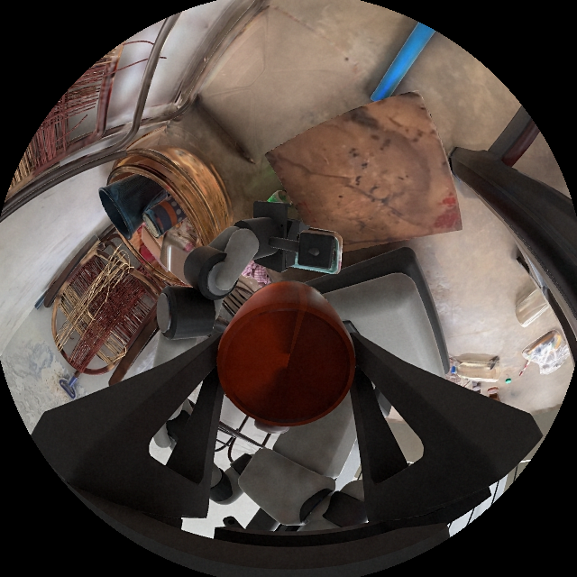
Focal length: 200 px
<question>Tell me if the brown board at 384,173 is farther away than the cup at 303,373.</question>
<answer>yes</answer>
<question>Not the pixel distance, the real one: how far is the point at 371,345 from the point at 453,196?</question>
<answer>approx. 0.368 m</answer>
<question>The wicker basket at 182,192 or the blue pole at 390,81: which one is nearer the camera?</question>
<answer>the blue pole</answer>
